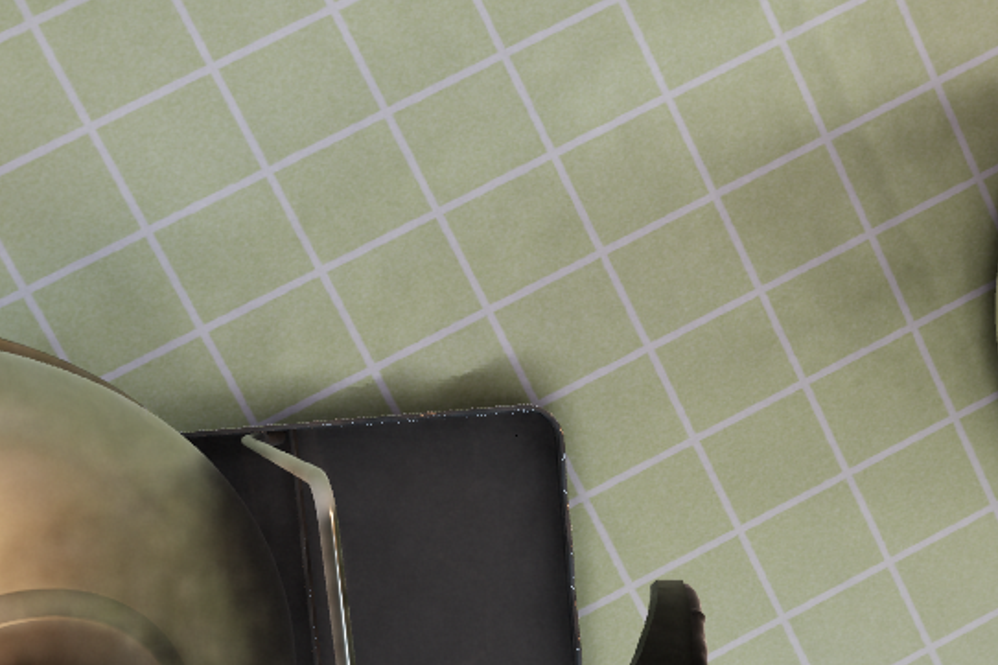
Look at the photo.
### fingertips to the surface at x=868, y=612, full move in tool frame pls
Right 6.1cm, then down 10.2cm, then forward 15.1cm.

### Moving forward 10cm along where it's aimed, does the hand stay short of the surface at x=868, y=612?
Yes.

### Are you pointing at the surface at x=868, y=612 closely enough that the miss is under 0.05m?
No.

